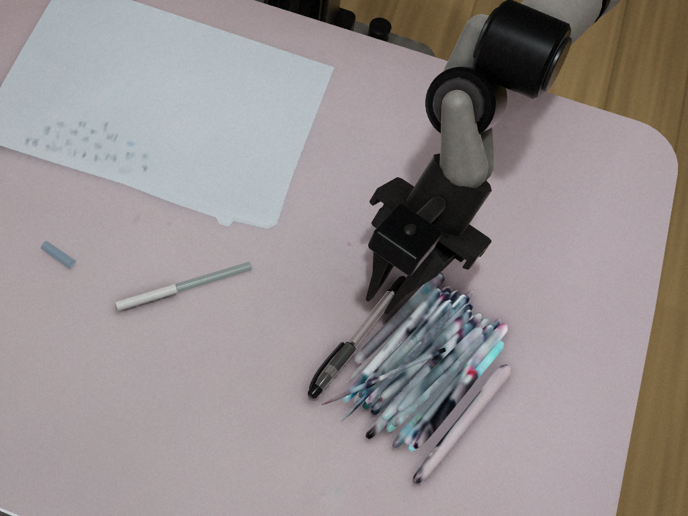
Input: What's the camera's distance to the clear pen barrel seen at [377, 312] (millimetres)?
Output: 855 mm.
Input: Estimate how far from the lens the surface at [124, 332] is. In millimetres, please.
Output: 834 mm.
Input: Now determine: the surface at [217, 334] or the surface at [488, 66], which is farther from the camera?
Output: The surface at [217, 334].
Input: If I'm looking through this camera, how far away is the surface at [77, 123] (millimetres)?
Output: 915 mm.
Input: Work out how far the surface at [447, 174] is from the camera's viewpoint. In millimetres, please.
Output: 755 mm.
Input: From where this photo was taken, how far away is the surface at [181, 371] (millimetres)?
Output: 825 mm.
